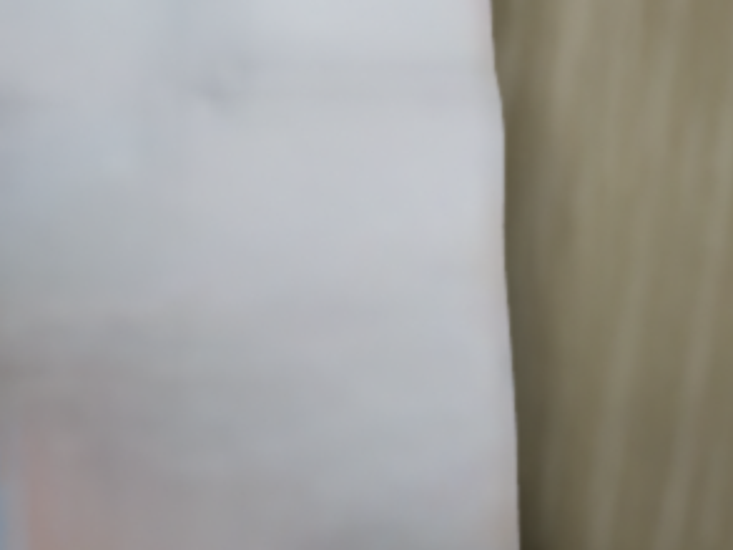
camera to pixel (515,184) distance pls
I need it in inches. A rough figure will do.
6

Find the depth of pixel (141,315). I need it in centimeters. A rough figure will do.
13

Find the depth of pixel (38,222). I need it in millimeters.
125

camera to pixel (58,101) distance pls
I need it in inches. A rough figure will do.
5

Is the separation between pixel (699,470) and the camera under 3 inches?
nope

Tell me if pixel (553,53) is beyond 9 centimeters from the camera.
yep

